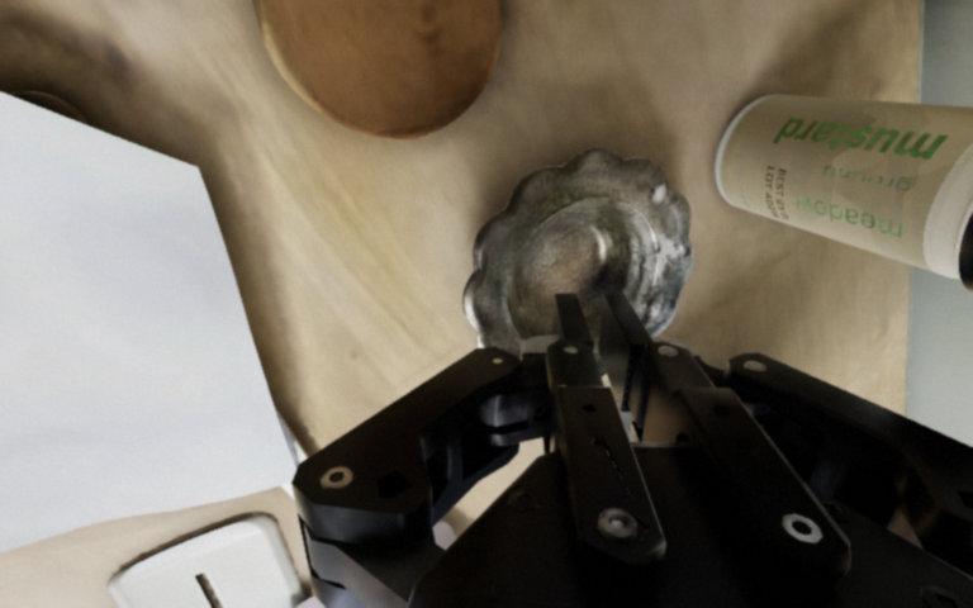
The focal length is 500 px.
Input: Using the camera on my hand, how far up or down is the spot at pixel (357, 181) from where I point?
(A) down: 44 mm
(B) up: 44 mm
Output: B
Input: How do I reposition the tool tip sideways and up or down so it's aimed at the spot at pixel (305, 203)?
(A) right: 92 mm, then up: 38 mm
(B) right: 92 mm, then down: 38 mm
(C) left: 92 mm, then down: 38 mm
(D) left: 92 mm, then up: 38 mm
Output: D
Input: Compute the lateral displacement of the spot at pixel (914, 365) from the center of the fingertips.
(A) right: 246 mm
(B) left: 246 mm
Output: A
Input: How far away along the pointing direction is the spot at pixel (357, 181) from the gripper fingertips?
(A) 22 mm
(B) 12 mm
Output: B
